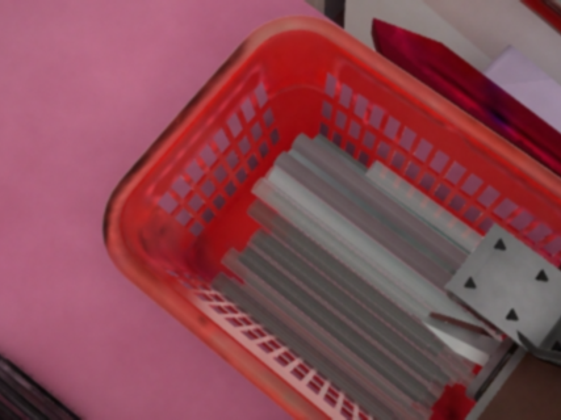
Q1. How far into the scene is the loose pen barrel near (322, 260), counting from the camera in centimetres?
A1. Around 36.3 cm

Q2. Looking at this photo, is the spot at pixel (214, 4) farther from the camera than the red plastic basket near (146, 243)? (Y/N)
A2. Y

Q3. If I'm looking through this camera, how far away is the spot at pixel (442, 410) in centimetres?
A3. Around 37.3 cm

